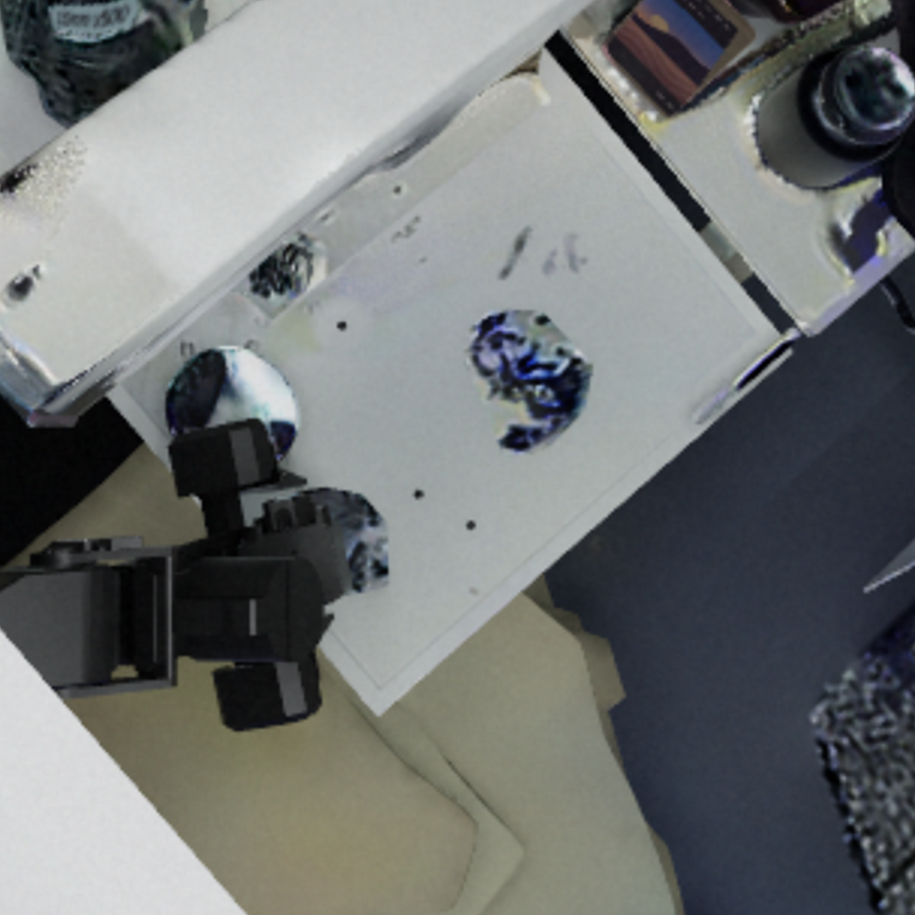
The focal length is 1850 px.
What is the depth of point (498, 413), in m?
1.299
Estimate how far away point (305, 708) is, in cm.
112.4
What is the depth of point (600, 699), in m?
1.555
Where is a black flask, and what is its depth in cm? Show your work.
Pixel: (826, 161)
Edge pixels: (786, 78), (855, 171)
Size in pixels = sqrt((855 - 786)^2 + (171 - 78)^2) = 116 px
Physical size: about 7.9 cm
Distance from the camera = focal length * physical size / size in pixels = 1850 * 7.9 / 116 = 126.0 cm
